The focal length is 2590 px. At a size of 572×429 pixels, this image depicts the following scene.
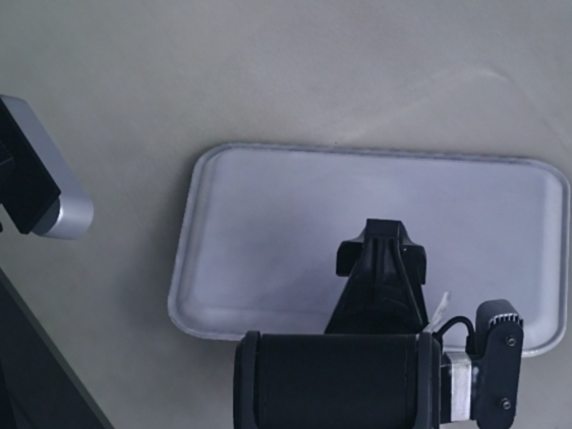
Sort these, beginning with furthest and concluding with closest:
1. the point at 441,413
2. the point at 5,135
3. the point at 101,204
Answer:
the point at 101,204, the point at 441,413, the point at 5,135

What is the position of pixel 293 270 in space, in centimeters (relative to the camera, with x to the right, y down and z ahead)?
(0.5, 3.8, 172.2)

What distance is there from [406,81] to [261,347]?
66.8cm

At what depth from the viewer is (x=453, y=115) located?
1849mm

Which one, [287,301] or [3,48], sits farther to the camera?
[3,48]

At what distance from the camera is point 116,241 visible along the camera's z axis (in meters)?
1.80

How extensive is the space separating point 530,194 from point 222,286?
0.749ft

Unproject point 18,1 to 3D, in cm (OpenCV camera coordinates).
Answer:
(-19.8, -15.8, 192.5)

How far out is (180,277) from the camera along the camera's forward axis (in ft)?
5.68

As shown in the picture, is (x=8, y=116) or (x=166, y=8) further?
(x=166, y=8)

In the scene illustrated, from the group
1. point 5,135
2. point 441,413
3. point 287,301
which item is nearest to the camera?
point 5,135

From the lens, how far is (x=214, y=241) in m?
1.75

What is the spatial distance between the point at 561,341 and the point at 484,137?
17.6cm

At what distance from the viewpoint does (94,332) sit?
1.76 meters

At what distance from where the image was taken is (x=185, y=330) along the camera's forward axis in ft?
5.56

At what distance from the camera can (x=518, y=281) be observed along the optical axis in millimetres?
1712

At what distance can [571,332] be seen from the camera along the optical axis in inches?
68.58

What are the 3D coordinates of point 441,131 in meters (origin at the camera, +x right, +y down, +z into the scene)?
(0.110, -0.059, 1.842)

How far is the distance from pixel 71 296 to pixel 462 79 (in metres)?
0.33

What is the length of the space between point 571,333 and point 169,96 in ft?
1.14

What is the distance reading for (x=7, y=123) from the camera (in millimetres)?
1263

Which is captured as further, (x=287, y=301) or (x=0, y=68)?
(x=0, y=68)

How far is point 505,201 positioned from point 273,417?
0.59m
